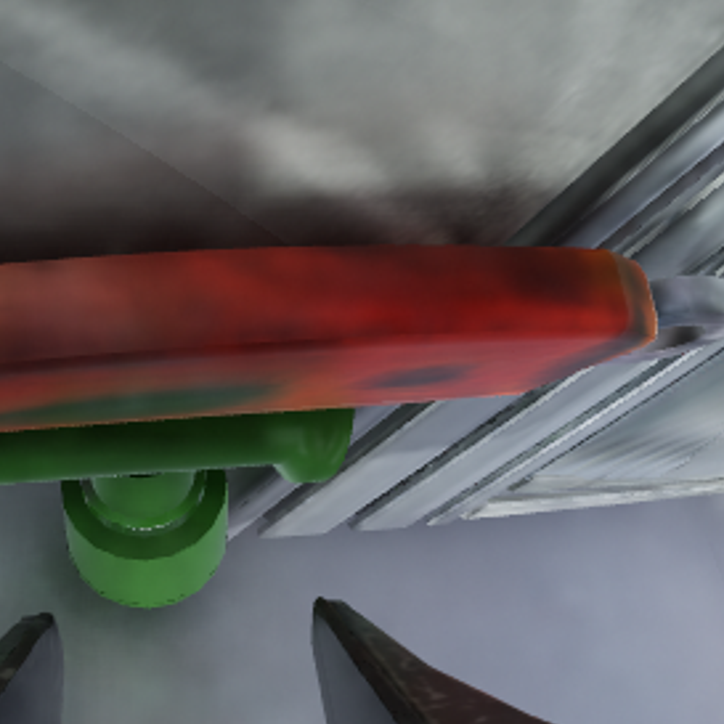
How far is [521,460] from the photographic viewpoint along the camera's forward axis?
8.86 inches

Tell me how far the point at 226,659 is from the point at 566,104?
0.456 feet

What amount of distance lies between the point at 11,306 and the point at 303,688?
0.139 metres

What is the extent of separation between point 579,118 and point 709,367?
0.118 meters

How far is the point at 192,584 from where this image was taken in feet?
0.536

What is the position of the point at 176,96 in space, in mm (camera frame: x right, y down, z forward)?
(-17, -26, 79)

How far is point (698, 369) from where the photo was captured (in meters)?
0.202

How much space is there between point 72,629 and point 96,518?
34 millimetres

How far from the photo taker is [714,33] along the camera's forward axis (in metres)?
0.097

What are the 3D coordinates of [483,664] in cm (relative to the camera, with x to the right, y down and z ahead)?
(3.7, 8.3, 23.4)

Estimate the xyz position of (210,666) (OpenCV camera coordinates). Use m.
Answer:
(-0.032, 0.067, 0.180)

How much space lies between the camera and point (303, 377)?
106mm

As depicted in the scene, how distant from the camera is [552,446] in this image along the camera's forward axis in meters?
0.219

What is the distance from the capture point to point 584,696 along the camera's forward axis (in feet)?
0.836

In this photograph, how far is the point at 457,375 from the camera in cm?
11.7

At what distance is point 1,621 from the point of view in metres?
0.155
